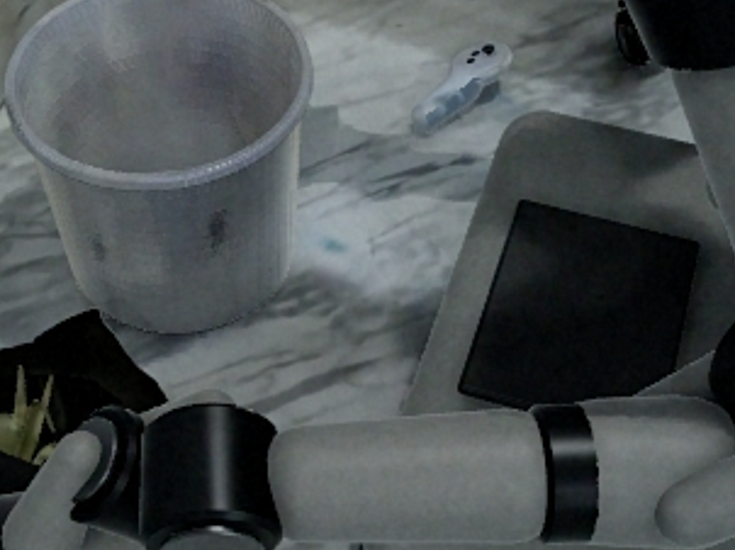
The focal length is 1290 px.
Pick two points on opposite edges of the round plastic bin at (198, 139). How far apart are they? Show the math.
Actual span ≈ 23.0 cm
Edge pixels: (34, 155), (298, 155)
Apparent span = 298 − 34 = 264 px
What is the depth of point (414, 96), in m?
1.438
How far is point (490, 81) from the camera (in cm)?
141.3
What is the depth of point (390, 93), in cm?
144.1
